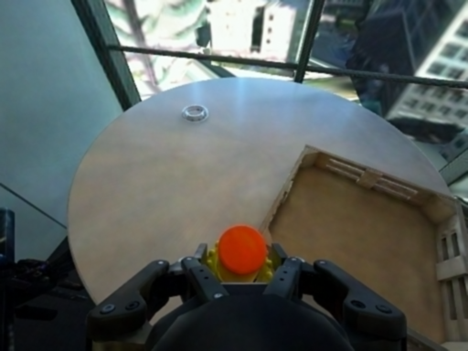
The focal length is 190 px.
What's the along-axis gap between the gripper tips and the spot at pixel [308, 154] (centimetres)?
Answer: ~24.4 cm.
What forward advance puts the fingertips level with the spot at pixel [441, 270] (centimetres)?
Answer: ~12.7 cm.
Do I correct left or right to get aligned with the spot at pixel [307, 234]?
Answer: Right.
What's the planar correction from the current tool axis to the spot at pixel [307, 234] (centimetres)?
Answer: Right 13.4 cm / down 3.2 cm.
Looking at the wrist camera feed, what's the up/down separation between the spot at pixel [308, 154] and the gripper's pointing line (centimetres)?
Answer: Up 12.8 cm.
